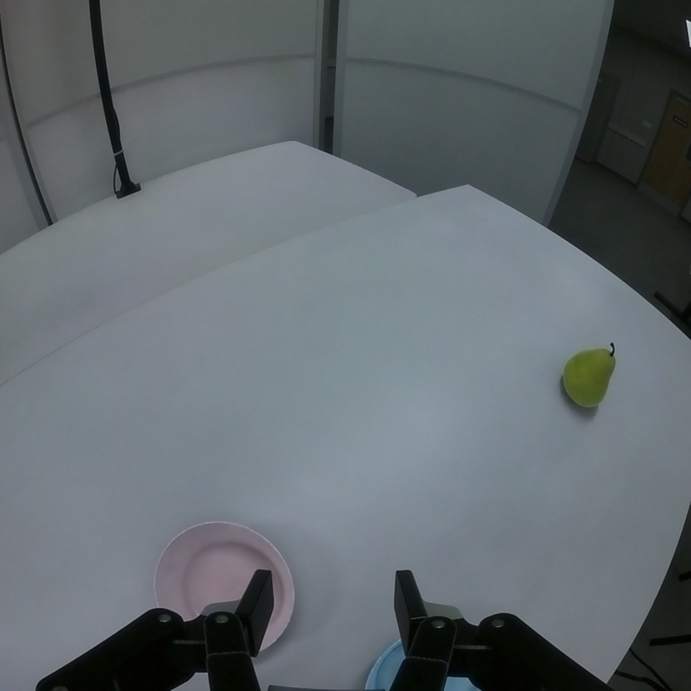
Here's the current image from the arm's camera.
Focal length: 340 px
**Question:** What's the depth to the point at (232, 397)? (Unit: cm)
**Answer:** 38.7 cm

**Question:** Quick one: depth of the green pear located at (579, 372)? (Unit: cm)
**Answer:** 37.6 cm

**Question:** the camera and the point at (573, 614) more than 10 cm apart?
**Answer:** Yes

